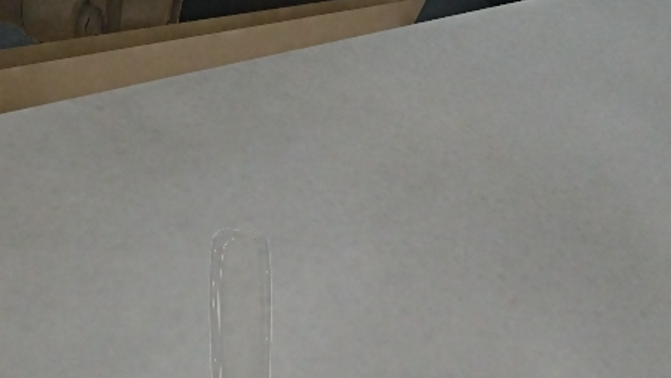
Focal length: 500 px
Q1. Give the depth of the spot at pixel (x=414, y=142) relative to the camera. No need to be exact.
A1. About 28cm.

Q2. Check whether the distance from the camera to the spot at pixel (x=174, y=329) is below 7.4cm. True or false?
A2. False.

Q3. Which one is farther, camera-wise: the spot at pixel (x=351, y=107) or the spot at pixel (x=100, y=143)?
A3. The spot at pixel (x=351, y=107).

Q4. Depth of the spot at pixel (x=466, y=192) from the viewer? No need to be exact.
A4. About 27cm.

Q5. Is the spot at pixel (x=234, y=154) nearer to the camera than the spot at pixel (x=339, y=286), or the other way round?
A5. The spot at pixel (x=339, y=286).

